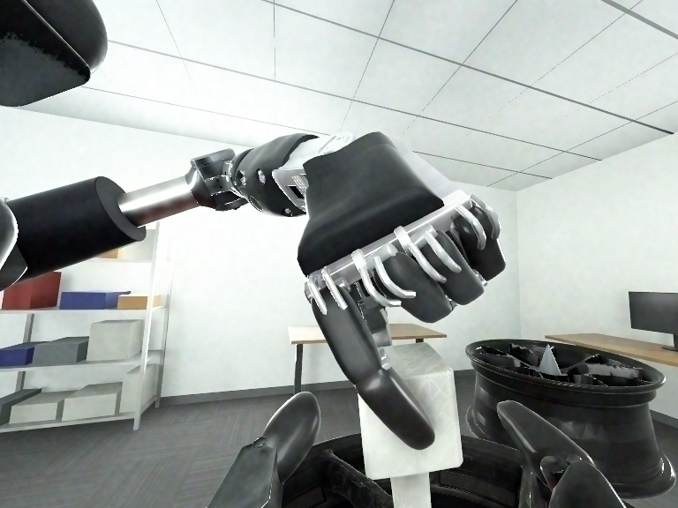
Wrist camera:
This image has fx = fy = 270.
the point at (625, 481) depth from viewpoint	474 millimetres
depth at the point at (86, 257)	373 millimetres
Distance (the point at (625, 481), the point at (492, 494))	460 millimetres
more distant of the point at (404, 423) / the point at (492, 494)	the point at (492, 494)
